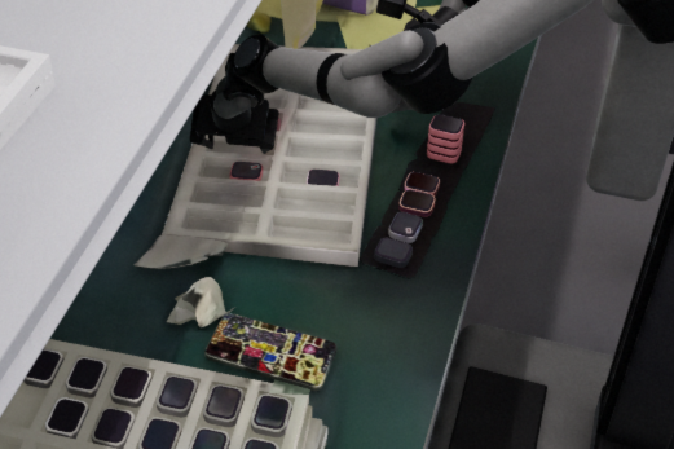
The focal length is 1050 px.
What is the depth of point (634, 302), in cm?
166.4
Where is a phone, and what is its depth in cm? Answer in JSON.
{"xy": [305, 370], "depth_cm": 138.0}
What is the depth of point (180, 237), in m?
1.56
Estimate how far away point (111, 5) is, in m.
1.21
